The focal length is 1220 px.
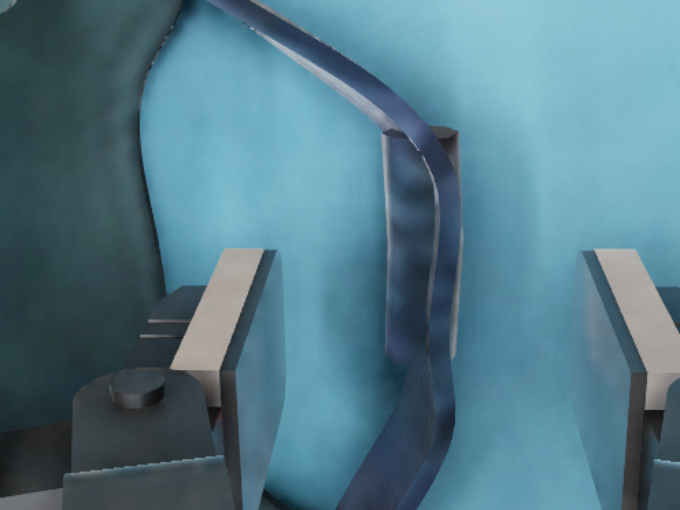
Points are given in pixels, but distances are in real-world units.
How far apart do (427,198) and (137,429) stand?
0.060m

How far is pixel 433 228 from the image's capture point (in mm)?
158

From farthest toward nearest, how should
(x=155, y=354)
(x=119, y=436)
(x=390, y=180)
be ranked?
(x=390, y=180) → (x=155, y=354) → (x=119, y=436)

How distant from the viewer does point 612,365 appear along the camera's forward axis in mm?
129

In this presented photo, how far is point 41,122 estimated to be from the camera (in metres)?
0.164

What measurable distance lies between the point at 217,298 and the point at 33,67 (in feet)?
0.149

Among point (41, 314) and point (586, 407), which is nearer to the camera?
point (586, 407)

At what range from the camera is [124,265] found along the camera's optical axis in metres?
0.173

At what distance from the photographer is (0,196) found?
0.547 feet

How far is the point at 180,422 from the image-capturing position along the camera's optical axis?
109 millimetres

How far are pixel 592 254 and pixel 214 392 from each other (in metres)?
0.052

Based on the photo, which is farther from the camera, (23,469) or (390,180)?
(390,180)

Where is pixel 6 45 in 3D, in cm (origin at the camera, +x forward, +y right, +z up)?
(15.8, -4.3, 2.7)

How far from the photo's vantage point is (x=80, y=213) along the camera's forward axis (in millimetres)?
170

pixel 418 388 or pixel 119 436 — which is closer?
pixel 119 436

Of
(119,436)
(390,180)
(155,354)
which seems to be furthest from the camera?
(390,180)

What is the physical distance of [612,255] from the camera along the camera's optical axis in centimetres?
14.7

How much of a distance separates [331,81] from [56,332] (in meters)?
0.054

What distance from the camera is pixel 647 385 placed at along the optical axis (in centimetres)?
11.9

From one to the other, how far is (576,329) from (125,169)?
6.5 cm

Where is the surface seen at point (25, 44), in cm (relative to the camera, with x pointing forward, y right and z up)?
(15.8, -4.1, 2.7)

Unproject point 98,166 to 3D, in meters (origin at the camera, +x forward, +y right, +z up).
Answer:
(0.168, -0.033, 0.012)
